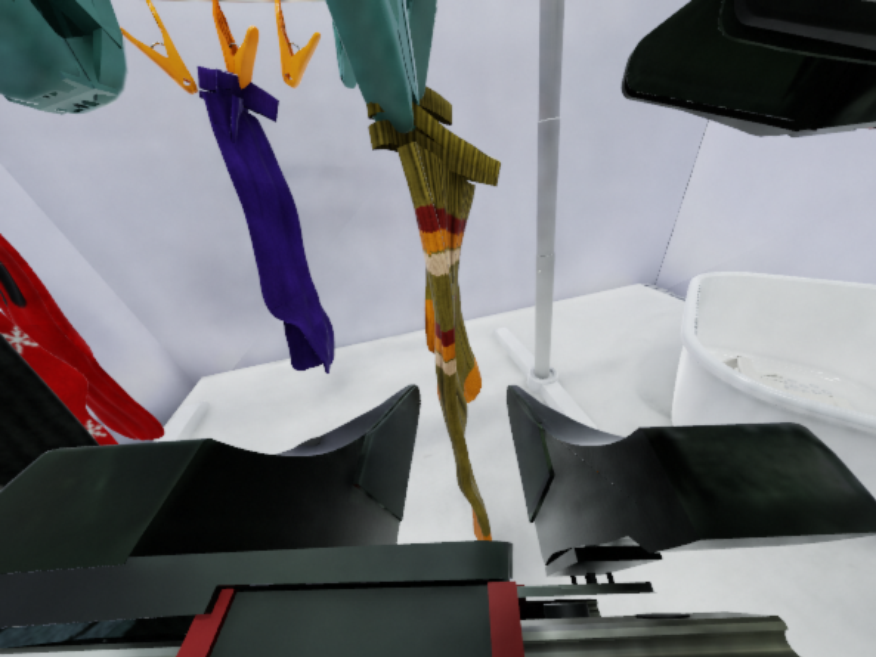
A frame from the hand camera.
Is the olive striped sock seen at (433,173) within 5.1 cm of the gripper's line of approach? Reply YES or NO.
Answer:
NO
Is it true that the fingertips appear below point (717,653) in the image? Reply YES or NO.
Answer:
NO
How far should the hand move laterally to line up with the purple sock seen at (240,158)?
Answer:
24.7 cm left
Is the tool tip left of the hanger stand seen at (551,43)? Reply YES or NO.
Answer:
YES
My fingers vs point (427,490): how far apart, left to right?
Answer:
4.8 cm left
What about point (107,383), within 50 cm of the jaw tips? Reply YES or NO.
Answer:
YES
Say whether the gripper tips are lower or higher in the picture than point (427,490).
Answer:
higher
